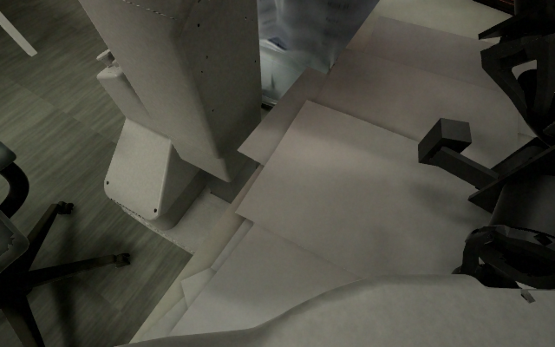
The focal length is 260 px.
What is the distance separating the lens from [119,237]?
1.058 metres

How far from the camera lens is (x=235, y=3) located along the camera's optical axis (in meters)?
0.363

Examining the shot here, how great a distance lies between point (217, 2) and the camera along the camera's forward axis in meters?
0.323

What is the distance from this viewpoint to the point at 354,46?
0.492m

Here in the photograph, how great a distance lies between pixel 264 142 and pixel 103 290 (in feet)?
3.197

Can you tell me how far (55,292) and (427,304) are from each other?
4.167 feet

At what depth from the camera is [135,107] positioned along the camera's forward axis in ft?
2.122

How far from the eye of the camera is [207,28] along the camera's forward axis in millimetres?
335

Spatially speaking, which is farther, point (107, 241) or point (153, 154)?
point (107, 241)

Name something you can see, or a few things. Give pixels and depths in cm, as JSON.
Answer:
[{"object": "paper", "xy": [395, 41], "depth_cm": 49.7}]

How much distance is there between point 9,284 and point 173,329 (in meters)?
0.957

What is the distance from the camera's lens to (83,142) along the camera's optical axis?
127.5 centimetres

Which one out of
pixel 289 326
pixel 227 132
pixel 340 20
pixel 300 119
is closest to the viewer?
pixel 289 326

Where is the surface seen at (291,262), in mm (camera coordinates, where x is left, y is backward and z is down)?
(-16, -288, 98)

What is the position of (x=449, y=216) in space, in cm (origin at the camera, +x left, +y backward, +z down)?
(-20.8, -31.6, 5.2)

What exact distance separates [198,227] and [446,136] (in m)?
0.757

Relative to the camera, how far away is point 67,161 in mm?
1224
